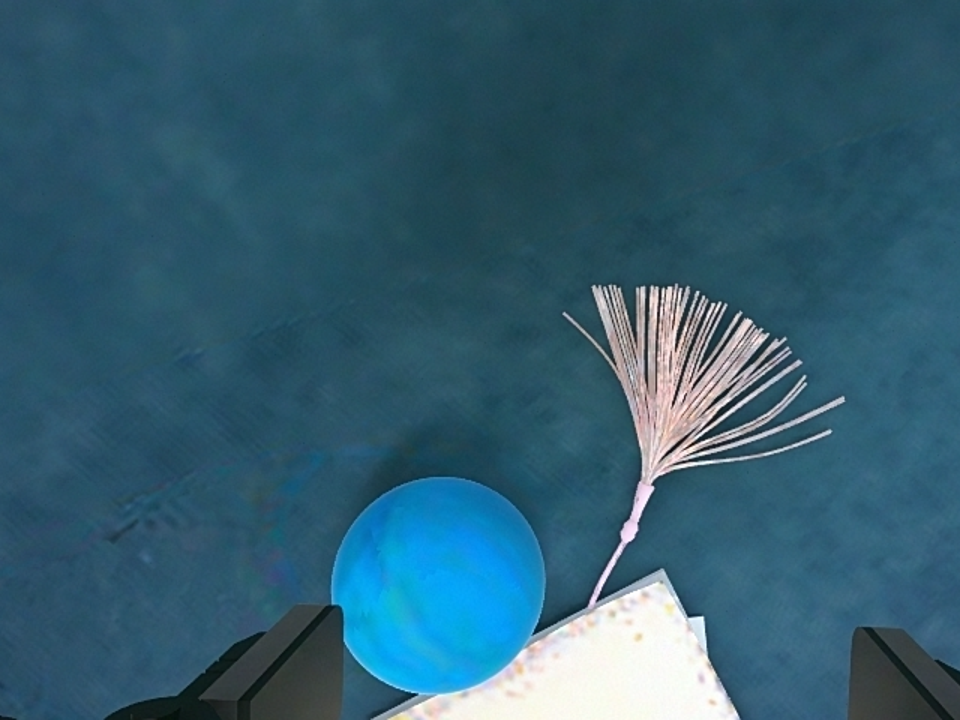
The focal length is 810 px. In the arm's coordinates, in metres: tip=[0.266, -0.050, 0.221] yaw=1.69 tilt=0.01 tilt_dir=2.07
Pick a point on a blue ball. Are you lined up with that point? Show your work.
Blue ball: at (429, 617)
Spot straight below the gripper: (591, 493)
Gap right in the image ≈ -0.043 m
Gap up in the image ≈ -0.021 m
Image right, in the arm's axes = (cos(yaw), sin(yaw)) = (cos(1.69), sin(1.69)) = (-0.119, 0.993)
Image up, in the arm's axes = (-sin(yaw), cos(yaw)) = (-0.993, -0.119)
Move = gap right * image right + gap up * image up = -0.043 * (-0.119, 0.993) + (-0.021) * (-0.993, -0.119) = (0.026, -0.040) m
Target = tip + move = (0.266, -0.050) + (0.026, -0.040) = (0.292, -0.090) m
Distance to move = sqrt(0.026^2 + (-0.040)^2) = 0.048 m
Lined up (within 0.02 m)? 0.048 >= 0.02, so no
